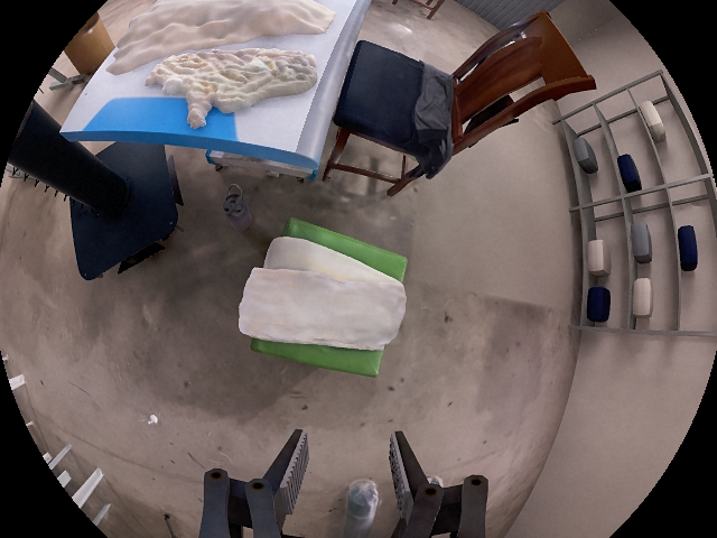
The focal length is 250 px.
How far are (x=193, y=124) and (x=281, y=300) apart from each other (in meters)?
0.460

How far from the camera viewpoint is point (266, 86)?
0.295 metres

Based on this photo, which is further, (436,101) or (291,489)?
(436,101)

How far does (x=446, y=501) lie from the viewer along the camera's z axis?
6.7 centimetres

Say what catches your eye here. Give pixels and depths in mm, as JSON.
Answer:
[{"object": "green stool", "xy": [318, 359], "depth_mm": 673}, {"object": "dark grey cloth", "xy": [434, 161], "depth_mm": 764}, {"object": "cream shirt", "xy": [267, 73], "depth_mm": 294}]

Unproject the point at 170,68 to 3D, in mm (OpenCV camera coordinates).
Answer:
(-313, -334, 243)

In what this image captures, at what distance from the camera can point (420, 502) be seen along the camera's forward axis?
65mm

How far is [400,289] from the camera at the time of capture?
0.746 m

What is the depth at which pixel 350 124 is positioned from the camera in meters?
0.680

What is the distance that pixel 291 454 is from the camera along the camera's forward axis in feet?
0.341

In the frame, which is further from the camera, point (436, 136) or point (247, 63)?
point (436, 136)

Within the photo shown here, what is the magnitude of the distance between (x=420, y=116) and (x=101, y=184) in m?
1.075

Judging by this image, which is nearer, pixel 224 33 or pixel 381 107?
pixel 224 33

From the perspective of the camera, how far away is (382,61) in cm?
71.0

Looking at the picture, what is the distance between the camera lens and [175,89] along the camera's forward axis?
0.253 m

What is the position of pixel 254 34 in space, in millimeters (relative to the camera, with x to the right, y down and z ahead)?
(-192, -435, 297)

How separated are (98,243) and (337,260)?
36.98 inches

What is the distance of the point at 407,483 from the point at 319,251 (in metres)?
0.631
